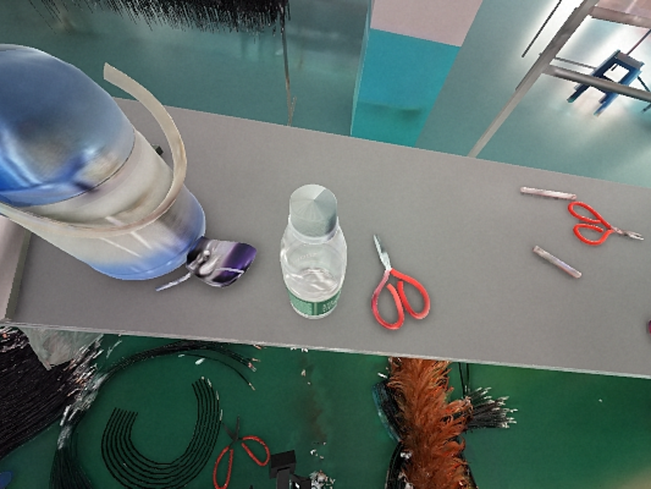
Operator: Tell me if the clear water bottle seen at [320, 285] is farther away than the black bristly mass seen at [257, 9]. Answer yes or no.
Robot: no
Operator: How far is the black bristly mass seen at [257, 9] to the blue container seen at [158, 224] (m)?
Robot: 1.671 m
Operator: What distance separates the brown feather duster seen at [420, 373] from the camera (m)?
Robot: 0.617 m
Operator: How far is the clear water bottle seen at [320, 285] to the brown feather duster seen at [420, 373] (m)?
Robot: 0.558 m
Operator: Work out how far the blue container seen at [158, 224] is from the camera's viewpoint. [m]
Robot: 0.272 m
Operator: From the point at [412, 281], how far is the point at [72, 209] (m)?
Robot: 0.342 m
